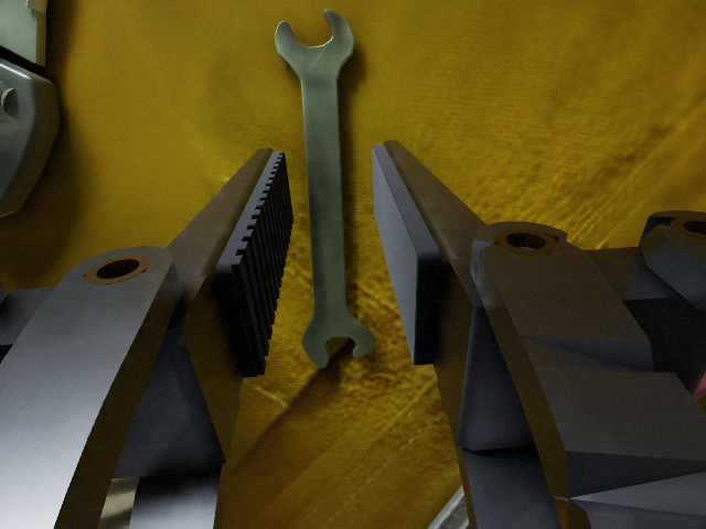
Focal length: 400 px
Taking depth into account, pixel column 383, row 308 and the small open end wrench near column 332, row 288 are 2.1 centimeters apart.
Comparing pixel column 79, row 392 with the small open end wrench near column 332, row 288, the nearer to the camera is pixel column 79, row 392.
Pixel column 143, row 354 and pixel column 79, row 392 sit about 0.6 centimeters from each other.
The Euclidean distance from pixel column 395, row 31 to pixel column 355, row 61 measures 1.5 centimeters.
The distance from the camera to pixel column 79, row 216 is 13.5 centimeters.
Between pixel column 383, row 308 and pixel column 143, row 354, the one that comes first in depth is pixel column 143, row 354.
